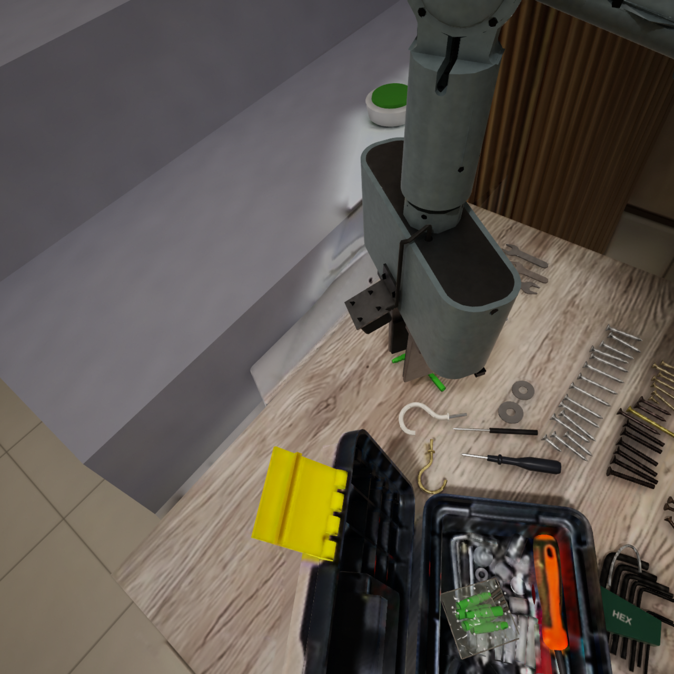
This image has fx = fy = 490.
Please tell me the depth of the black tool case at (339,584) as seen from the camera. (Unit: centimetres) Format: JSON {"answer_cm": 28.8}
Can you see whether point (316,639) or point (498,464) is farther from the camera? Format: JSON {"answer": "point (498,464)"}
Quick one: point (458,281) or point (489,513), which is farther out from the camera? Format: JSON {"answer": "point (489,513)"}
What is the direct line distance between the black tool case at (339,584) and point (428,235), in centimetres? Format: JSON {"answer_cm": 21.3}
